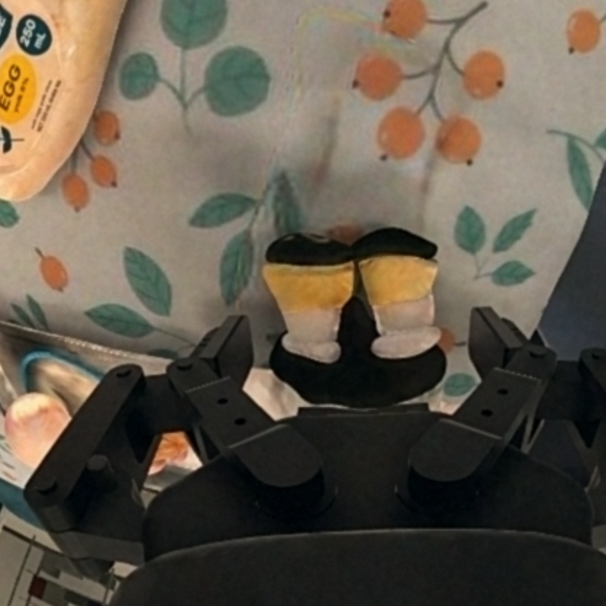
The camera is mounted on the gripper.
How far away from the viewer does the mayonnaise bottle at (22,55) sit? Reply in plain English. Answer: As far as I can tell, the mayonnaise bottle at (22,55) is 105 mm from the camera.
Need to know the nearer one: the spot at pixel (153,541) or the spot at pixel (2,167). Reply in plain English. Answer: The nearer to the camera, of the spot at pixel (153,541) and the spot at pixel (2,167), is the spot at pixel (153,541).
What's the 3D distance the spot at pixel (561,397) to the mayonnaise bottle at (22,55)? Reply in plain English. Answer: From the spot at pixel (561,397) to the mayonnaise bottle at (22,55) it is 216 mm.
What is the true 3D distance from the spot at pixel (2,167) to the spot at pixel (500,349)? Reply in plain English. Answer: Taking depth into account, the spot at pixel (2,167) and the spot at pixel (500,349) are 206 mm apart.
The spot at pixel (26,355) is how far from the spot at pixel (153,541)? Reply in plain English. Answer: In the real scene, the spot at pixel (153,541) and the spot at pixel (26,355) are separated by 291 mm, point to point.
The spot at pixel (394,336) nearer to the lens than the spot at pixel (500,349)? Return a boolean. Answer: false
